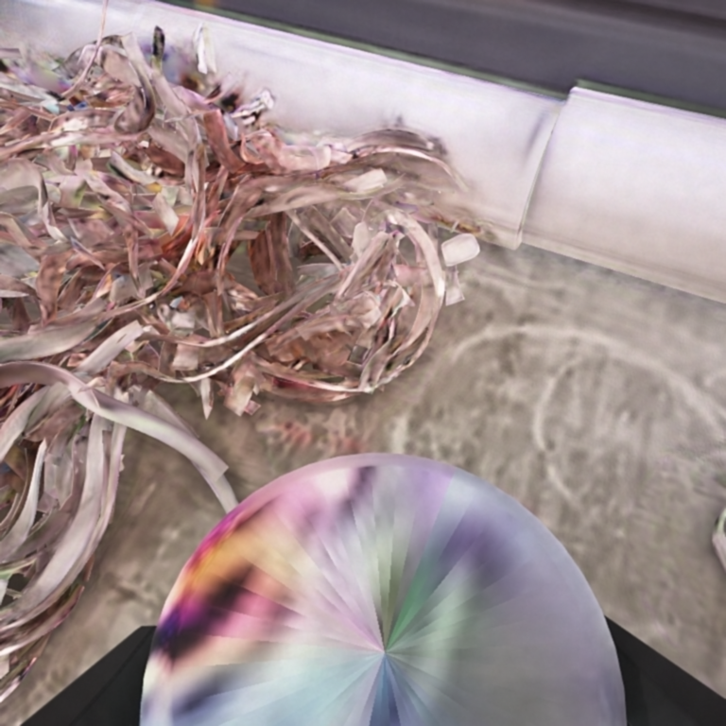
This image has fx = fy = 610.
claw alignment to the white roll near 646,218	right 6.1 inches, up 1.6 inches
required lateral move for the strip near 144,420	left
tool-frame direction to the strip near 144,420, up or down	down
